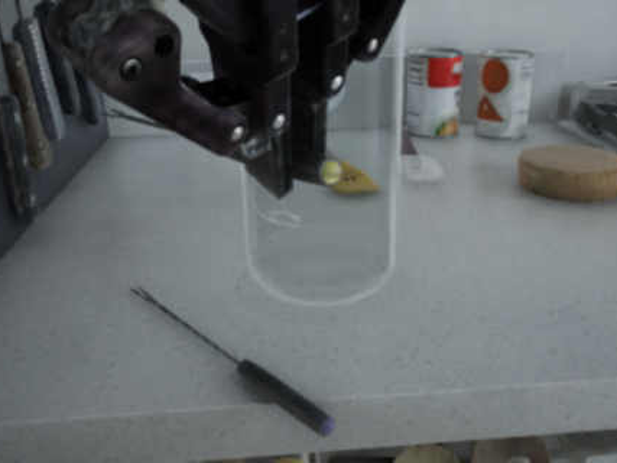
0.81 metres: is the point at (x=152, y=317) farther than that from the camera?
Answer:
no
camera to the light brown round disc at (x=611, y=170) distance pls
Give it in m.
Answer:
0.627 metres
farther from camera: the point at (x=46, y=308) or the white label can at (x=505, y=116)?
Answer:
the white label can at (x=505, y=116)
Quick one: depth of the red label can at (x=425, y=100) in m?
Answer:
0.865 metres
